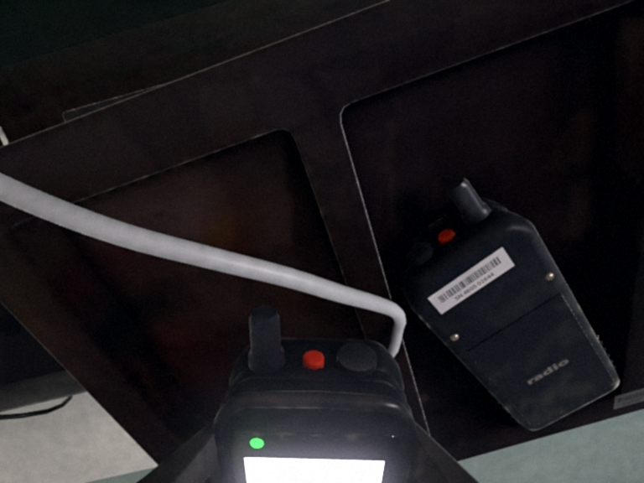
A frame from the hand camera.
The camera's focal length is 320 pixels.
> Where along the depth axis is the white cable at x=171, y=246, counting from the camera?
Approx. 6 cm.
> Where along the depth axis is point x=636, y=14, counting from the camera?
Approx. 10 cm.
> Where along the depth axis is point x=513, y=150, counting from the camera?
Approx. 13 cm.
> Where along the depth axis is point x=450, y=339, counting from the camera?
Approx. 13 cm.
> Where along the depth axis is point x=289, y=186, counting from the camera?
Approx. 13 cm.
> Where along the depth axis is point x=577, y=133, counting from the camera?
Approx. 13 cm.
